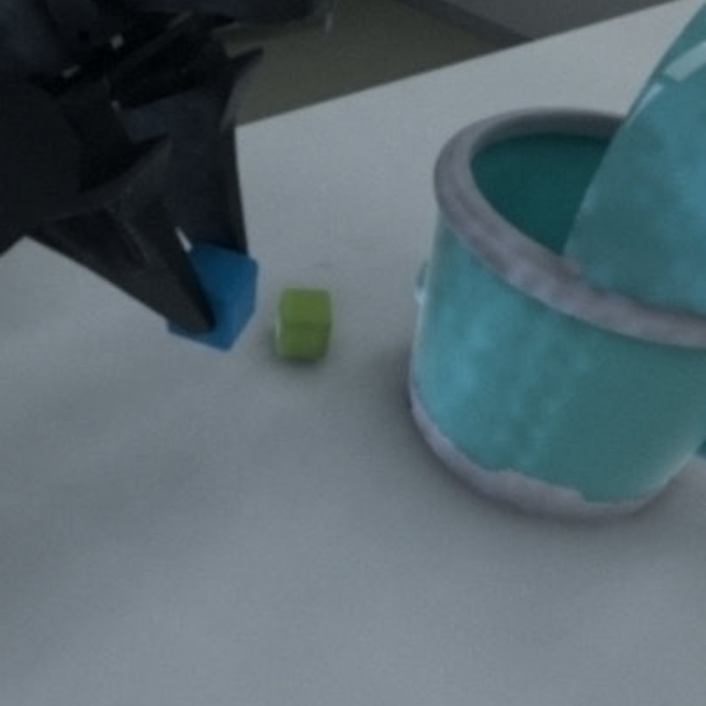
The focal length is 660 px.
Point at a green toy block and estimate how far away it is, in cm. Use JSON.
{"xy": [299, 322], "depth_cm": 32.5}
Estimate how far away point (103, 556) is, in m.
0.259
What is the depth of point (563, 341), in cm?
22.1
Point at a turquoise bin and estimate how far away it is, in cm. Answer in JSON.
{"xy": [539, 341], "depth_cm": 22.6}
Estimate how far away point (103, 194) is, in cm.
15.9
